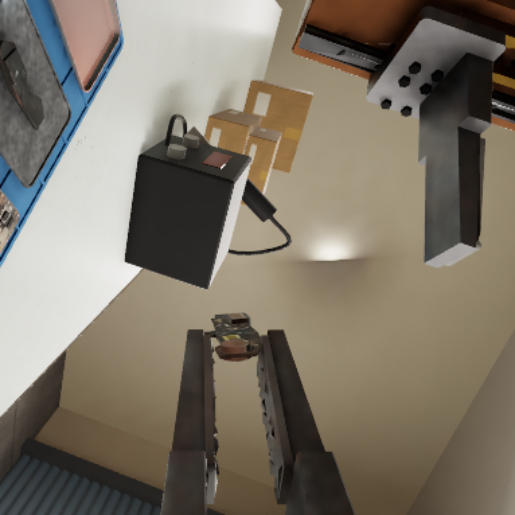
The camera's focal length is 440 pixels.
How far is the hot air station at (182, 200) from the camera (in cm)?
59.2
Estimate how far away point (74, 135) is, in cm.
37.4
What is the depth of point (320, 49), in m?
0.167
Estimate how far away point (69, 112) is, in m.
0.338
